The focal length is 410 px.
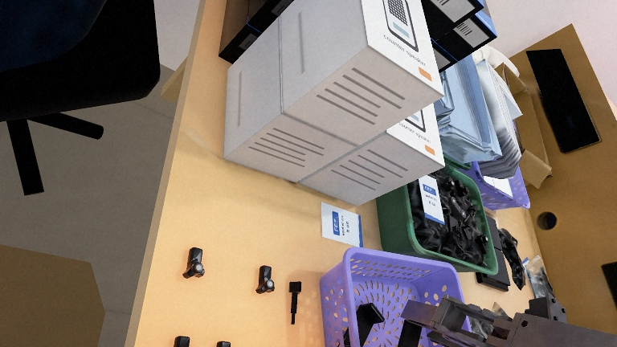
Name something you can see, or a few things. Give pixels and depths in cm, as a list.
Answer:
- white box [386, 78]: 36.7 cm
- white boxes [281, 141]: 45.3 cm
- purple plastic basket [344, 282]: 46.2 cm
- white label [430, 187]: 64.6 cm

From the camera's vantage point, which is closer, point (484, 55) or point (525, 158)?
point (525, 158)

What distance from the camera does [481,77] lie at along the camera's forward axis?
33.23 inches

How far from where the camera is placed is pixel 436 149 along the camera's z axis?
0.512m

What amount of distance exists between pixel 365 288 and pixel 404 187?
0.498 ft

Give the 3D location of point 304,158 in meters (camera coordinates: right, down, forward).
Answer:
(-0.004, -0.018, 0.489)

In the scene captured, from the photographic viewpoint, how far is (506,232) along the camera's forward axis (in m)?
0.915

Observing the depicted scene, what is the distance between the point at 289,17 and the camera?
446 mm

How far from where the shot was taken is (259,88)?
1.498 feet

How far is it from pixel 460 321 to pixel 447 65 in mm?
382

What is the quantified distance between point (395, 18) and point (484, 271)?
1.457 ft

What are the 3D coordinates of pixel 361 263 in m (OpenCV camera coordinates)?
(0.065, 0.112, 0.513)

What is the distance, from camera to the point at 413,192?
62.4 cm

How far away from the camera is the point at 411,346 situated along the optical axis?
43.6cm

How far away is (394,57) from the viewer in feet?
1.158

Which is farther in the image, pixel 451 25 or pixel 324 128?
pixel 451 25

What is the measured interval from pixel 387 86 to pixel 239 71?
21.1cm
